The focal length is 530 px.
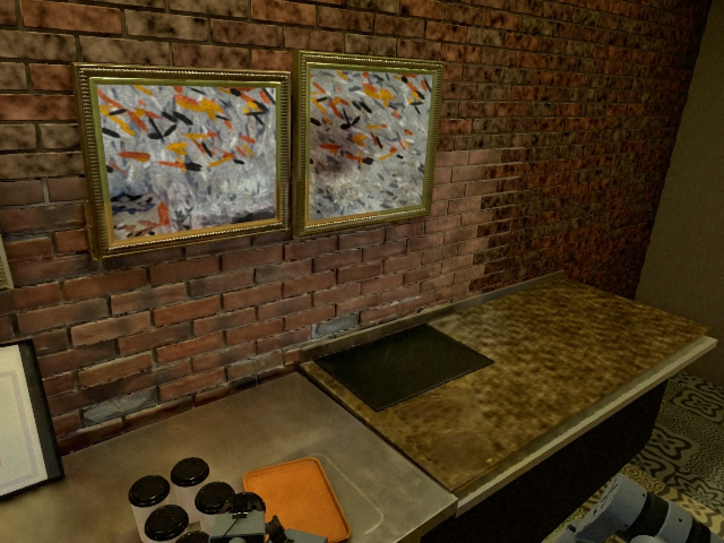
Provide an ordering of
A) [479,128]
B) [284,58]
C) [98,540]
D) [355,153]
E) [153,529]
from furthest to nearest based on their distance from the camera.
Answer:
[479,128] > [355,153] > [284,58] > [98,540] > [153,529]

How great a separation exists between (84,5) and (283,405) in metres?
1.281

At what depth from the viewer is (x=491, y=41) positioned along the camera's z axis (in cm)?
215.7

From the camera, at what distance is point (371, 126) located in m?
1.890

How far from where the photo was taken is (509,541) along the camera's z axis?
2.002 m

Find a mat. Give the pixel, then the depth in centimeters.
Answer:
(427, 367), 206.2 centimeters

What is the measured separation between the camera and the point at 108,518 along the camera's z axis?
1.318 meters

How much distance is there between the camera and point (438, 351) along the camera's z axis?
7.167 feet

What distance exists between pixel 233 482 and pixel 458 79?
167.5 cm

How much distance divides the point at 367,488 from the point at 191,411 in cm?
65.3

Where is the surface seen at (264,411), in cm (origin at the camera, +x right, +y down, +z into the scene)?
(-32.6, 46.5, 176.0)

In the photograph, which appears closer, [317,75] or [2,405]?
[2,405]

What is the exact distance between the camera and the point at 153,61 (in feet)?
4.620

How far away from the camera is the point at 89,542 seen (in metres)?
1.251

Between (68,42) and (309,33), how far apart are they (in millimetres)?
692

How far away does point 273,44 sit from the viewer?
5.240 ft

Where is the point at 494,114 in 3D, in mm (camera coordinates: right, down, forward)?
(583, -687, 2318)

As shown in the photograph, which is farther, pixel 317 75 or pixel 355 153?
pixel 355 153
